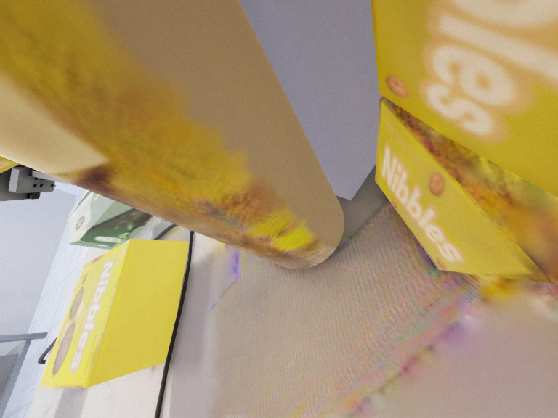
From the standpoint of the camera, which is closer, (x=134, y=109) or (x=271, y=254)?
(x=134, y=109)

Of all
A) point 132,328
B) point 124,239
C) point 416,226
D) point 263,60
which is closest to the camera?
point 263,60

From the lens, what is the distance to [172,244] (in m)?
0.227

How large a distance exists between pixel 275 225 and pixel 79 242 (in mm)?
363

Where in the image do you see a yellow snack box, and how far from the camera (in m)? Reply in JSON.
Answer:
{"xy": [130, 308], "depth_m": 0.174}

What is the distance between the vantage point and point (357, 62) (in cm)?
9.6

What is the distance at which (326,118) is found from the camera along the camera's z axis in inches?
3.84

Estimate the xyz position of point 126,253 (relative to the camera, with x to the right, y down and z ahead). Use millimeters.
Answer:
(-154, 45, 188)

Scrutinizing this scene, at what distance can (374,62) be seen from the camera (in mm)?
106

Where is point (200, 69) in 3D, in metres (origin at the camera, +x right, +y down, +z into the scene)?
(-0.017, -0.030, 0.040)

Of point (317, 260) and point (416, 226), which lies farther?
point (317, 260)

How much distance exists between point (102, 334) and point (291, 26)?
24.3 cm

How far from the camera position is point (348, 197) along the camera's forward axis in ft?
0.528

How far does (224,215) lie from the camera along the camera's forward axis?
0.223ft

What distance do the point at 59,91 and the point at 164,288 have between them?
0.220 m

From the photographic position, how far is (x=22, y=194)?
8.14 inches

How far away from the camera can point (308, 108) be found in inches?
3.61

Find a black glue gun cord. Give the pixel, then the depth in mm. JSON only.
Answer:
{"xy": [188, 263], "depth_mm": 223}

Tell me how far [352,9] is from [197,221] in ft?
0.362
